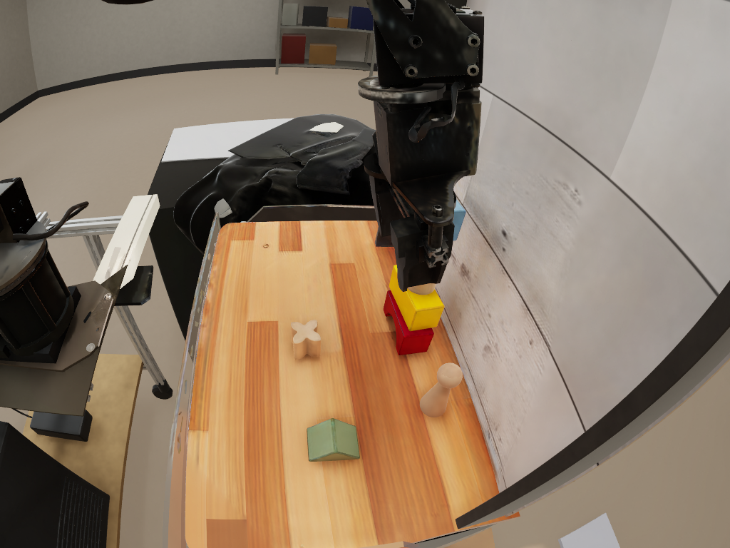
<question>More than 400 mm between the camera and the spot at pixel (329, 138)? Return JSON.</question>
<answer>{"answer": true}</answer>
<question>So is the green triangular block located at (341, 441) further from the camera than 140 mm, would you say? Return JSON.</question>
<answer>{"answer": true}</answer>
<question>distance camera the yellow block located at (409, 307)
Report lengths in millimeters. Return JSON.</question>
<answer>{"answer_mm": 321}</answer>
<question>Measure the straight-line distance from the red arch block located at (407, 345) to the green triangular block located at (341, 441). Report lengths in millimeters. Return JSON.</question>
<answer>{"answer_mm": 111}</answer>
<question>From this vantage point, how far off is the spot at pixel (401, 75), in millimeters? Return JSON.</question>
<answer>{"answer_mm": 137}</answer>
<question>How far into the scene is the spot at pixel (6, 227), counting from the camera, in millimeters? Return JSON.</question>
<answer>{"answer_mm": 205}</answer>
